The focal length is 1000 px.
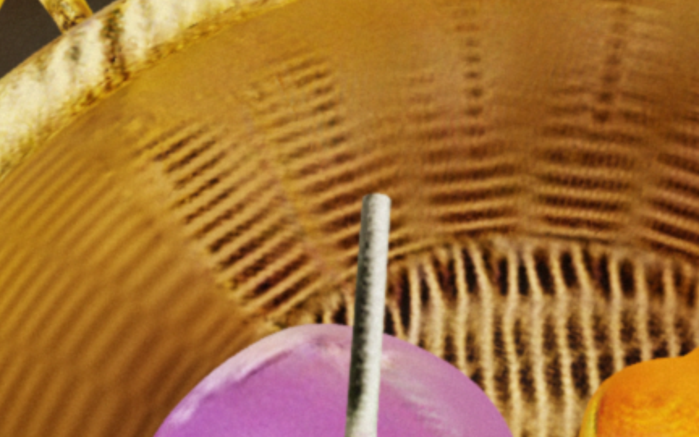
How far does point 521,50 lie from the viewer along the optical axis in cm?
19.1

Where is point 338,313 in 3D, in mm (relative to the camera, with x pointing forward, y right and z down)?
(233, -3, 22)

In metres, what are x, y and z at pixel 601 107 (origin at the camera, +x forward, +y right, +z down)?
(0.204, 0.051, -0.022)

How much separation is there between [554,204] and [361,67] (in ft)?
0.195

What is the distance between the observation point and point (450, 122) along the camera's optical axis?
0.684 feet

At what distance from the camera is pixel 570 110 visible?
0.674 feet

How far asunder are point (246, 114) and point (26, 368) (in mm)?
66

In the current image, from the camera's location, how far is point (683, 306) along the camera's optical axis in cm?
22.6

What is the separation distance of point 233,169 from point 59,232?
39mm

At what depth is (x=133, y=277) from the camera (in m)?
0.204

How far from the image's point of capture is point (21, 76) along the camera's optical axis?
0.108 m

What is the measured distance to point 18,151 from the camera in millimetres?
110

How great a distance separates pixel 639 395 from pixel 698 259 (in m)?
0.059

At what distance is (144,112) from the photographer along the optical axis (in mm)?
165

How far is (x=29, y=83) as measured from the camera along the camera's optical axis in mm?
108

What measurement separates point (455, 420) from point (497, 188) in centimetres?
6.2

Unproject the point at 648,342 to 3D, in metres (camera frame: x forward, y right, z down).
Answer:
(0.226, 0.066, 0.028)
